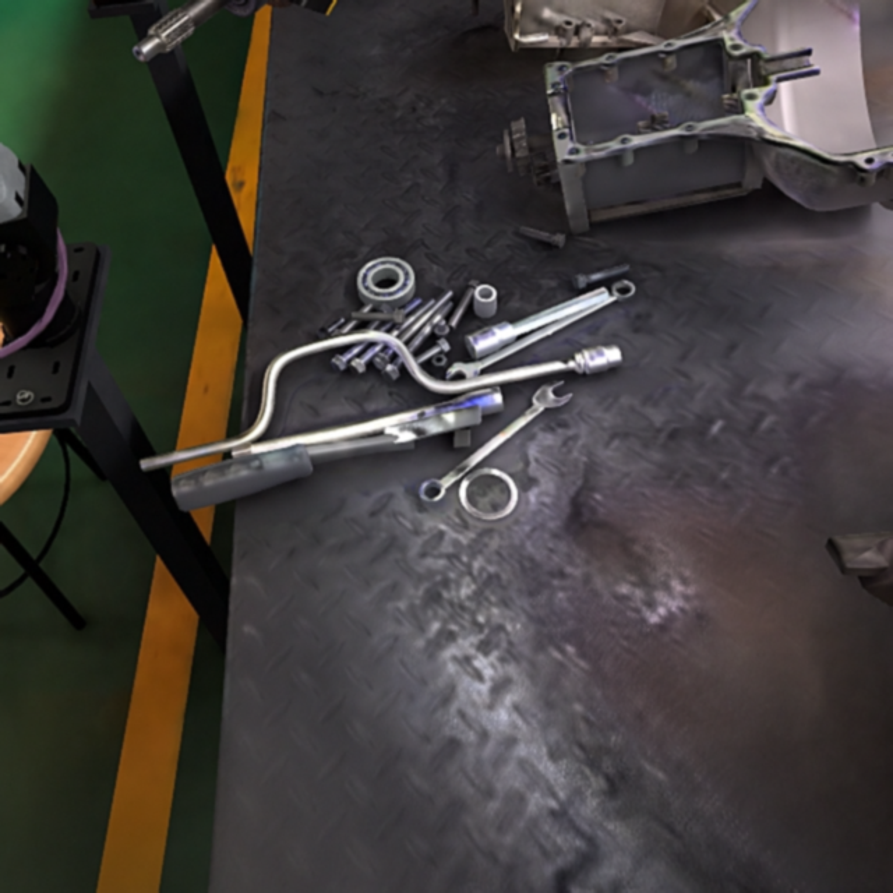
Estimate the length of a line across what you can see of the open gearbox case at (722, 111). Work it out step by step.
Physical size ≈ 34.0 cm
Edge pixels: (512, 128), (866, 101)
Apparent size = sqrt((866 - 512)^2 + (128 - 101)^2) = 355 px
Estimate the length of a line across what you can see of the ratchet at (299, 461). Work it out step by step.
Physical size ≈ 24.3 cm
Edge pixels: (173, 491), (481, 420)
Apparent size = sqrt((481 - 173)^2 + (491 - 420)^2) = 316 px
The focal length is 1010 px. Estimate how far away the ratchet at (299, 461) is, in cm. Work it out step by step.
Distance = focal length * physical size / apparent size = 1010 * 24.3 / 316 = 77.7 cm
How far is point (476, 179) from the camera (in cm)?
98.8
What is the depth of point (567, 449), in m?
0.799
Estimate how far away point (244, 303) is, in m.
1.759
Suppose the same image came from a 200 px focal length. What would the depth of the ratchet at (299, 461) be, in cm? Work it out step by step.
Distance = focal length * physical size / apparent size = 200 * 24.3 / 316 = 15.4 cm
